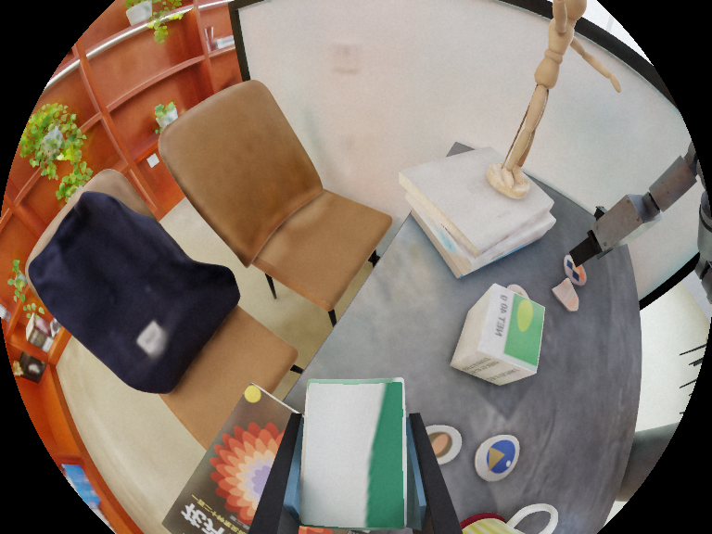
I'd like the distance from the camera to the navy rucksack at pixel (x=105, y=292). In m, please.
0.337 m
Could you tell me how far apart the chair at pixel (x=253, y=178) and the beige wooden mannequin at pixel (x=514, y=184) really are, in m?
0.665 m
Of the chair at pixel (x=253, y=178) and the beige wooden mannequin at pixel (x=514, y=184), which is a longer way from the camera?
the chair
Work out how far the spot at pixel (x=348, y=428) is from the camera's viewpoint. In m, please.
0.065 m
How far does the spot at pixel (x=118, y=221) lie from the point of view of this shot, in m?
0.329 m
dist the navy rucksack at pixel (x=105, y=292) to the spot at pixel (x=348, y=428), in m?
0.606 m
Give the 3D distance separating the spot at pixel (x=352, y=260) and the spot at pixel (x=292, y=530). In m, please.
0.710 m
